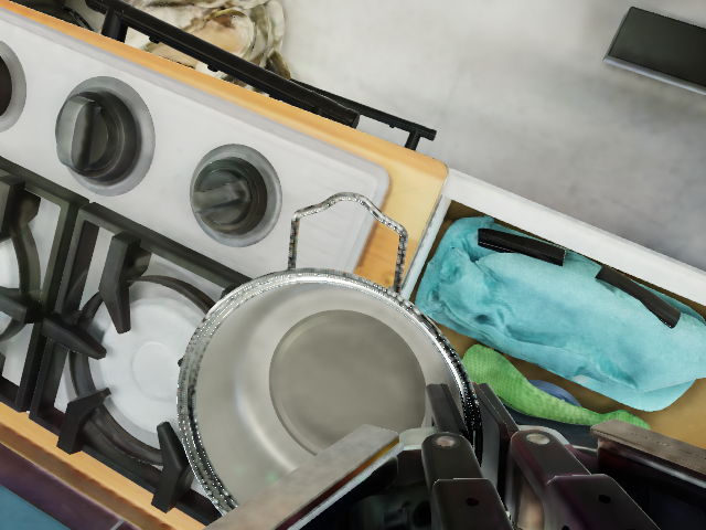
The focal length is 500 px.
(1) From where this photo was taken, how far away is the light blue cloth at (510, 273)?
Solution: 288mm
(2) Figure out whether the stove knob at (108, 149) or the spot at pixel (500, 353) is nearer the camera.
Solution: the stove knob at (108, 149)
(3) State how much farther from the camera the spot at pixel (281, 17) is than the spot at pixel (30, 25).
Solution: 505mm
(4) Please verify whether the lens is less than 100mm from the spot at pixel (134, 98). Yes or no?
Solution: no
(5) depth of the spot at pixel (147, 404)
Solution: 272mm
(6) What's the distance to the spot at pixel (145, 377) from the camera position?
Solution: 271mm
(7) How far does the camera sit from the spot at pixel (157, 20)?
Solution: 325mm
(8) How far are the spot at pixel (500, 353) and the light blue cloth at (510, 273) from each other?
Solution: 66mm
